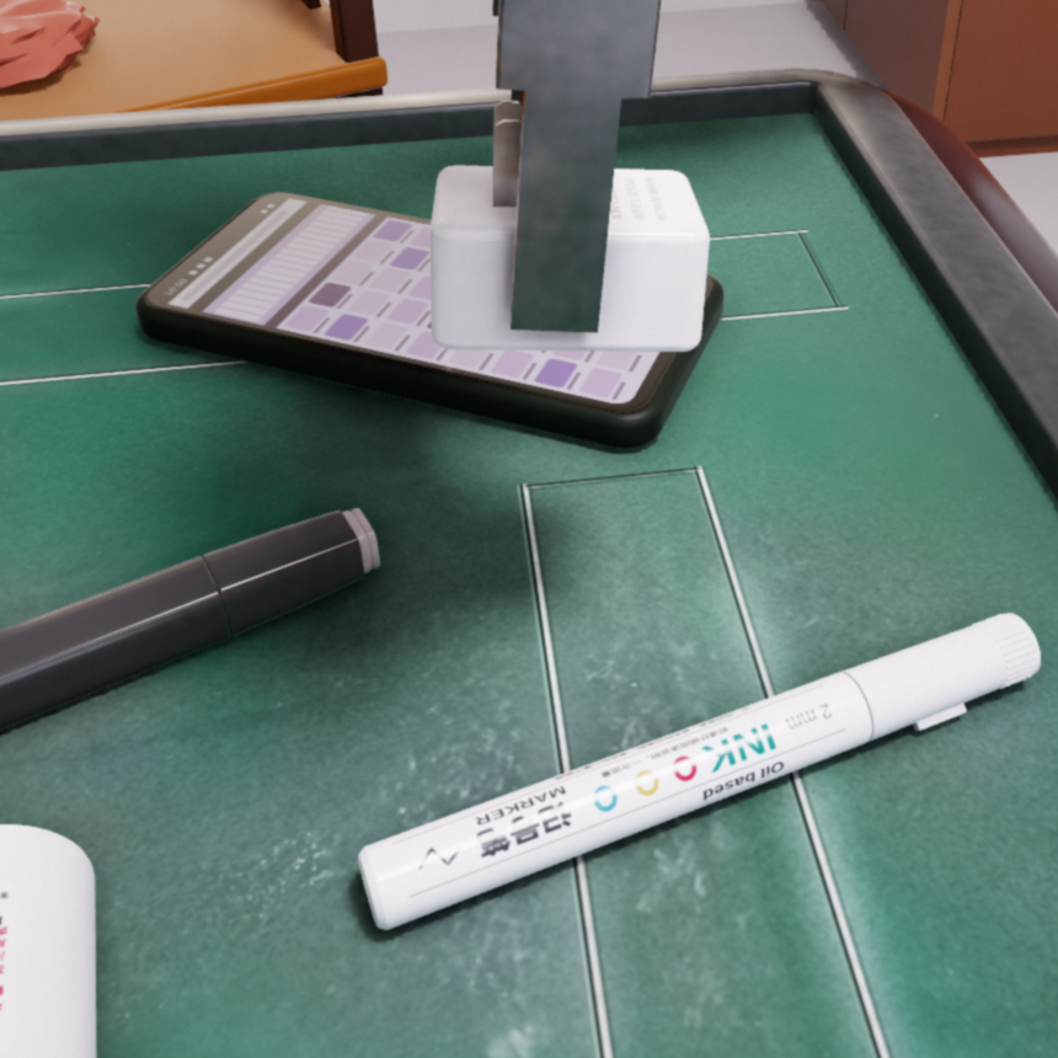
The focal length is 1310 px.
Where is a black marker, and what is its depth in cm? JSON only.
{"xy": [10, 661], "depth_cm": 27.1}
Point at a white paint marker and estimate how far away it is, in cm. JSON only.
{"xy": [588, 811], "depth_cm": 24.4}
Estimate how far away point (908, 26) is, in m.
2.086
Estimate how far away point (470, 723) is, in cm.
27.7
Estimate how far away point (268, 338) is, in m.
0.373
